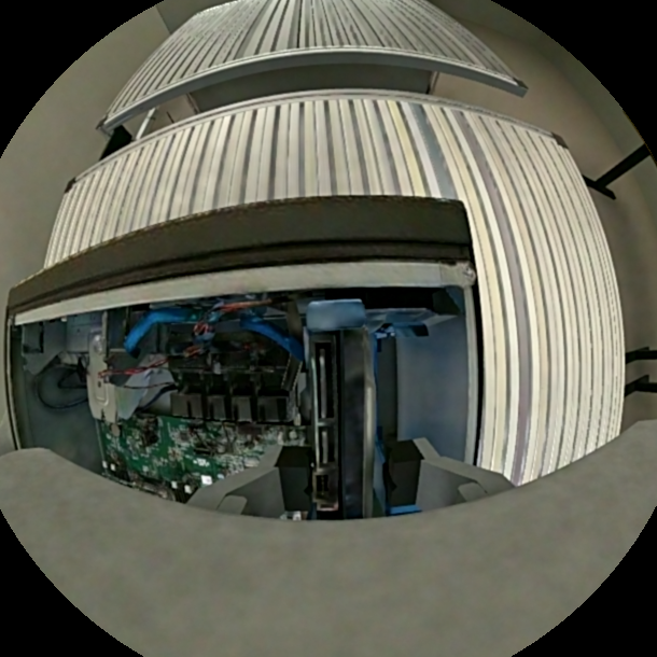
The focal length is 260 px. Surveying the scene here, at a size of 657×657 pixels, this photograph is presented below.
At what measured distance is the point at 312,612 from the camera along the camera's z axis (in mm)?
15

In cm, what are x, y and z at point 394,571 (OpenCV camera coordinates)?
(0.8, 3.0, 2.1)

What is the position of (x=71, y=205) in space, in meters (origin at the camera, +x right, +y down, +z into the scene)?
(-0.584, -0.287, 0.321)

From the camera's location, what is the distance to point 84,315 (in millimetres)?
176

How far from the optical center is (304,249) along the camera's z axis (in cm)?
10.1

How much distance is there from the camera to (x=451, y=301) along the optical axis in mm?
118

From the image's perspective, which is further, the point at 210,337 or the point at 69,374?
the point at 69,374

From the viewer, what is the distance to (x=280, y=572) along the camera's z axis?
0.021 metres

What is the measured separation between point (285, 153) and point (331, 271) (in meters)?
0.303

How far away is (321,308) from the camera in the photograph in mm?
66

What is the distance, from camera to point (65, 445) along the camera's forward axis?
17.4 cm

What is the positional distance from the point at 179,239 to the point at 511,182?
1.490ft

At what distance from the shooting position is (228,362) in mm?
166

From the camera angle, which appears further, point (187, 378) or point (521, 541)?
point (187, 378)

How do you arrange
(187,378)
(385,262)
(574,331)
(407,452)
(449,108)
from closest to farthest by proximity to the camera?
(407,452)
(385,262)
(187,378)
(574,331)
(449,108)

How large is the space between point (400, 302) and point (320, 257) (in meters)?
0.059

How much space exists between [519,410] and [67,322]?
1.806 feet

